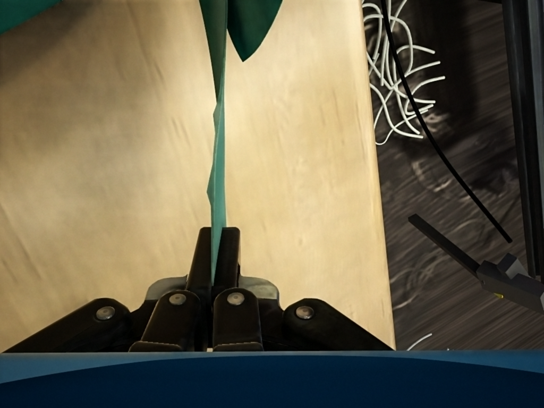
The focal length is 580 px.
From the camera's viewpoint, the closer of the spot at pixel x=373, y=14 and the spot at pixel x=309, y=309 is the spot at pixel x=309, y=309.
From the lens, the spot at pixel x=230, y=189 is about 26.5 cm away.
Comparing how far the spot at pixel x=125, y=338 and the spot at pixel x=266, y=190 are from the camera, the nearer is the spot at pixel x=125, y=338.
